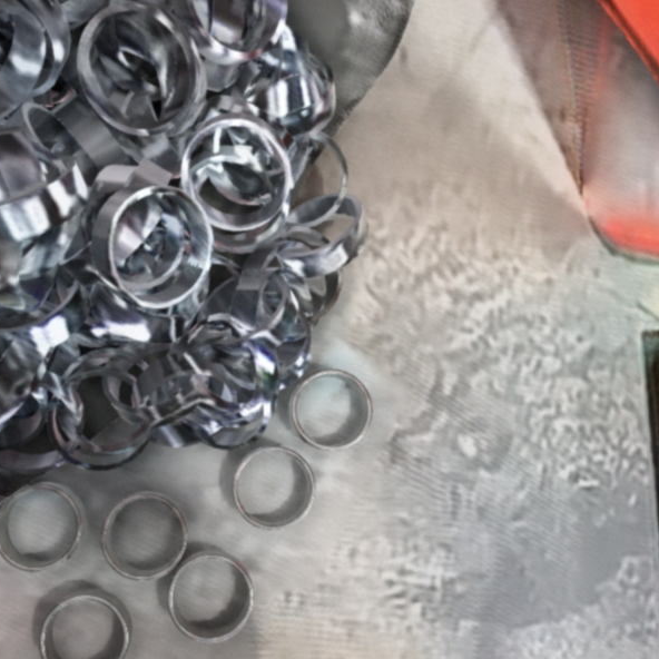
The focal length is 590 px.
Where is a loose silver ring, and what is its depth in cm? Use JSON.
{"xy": [341, 375], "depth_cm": 27.7}
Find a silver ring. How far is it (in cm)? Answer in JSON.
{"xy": [199, 220], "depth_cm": 22.6}
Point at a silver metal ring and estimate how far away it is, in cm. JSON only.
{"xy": [179, 619], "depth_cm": 26.1}
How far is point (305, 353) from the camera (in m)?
0.262
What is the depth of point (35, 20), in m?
0.200
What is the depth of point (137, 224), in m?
0.219
